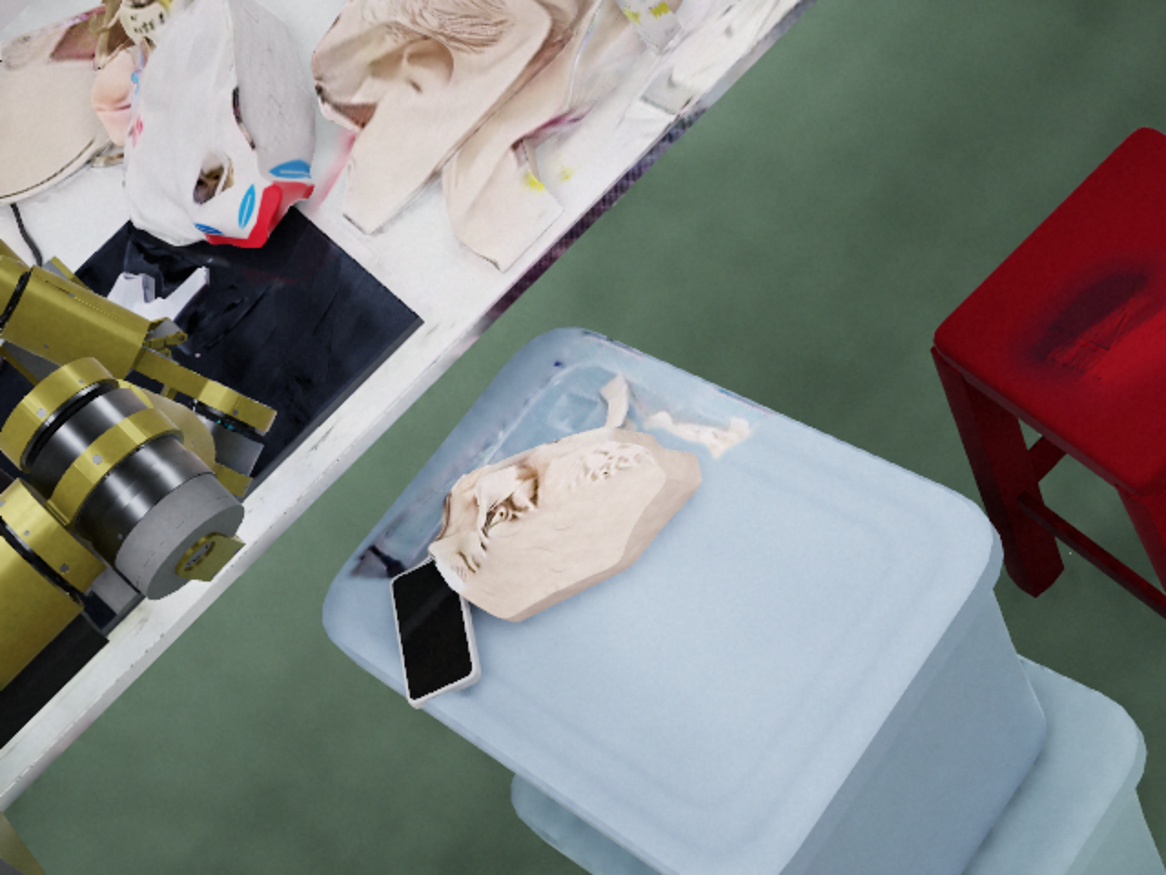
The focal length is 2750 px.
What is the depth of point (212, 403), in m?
2.262
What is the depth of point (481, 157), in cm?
256.8
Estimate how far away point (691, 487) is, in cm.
244.3
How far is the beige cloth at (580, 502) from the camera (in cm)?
251.0
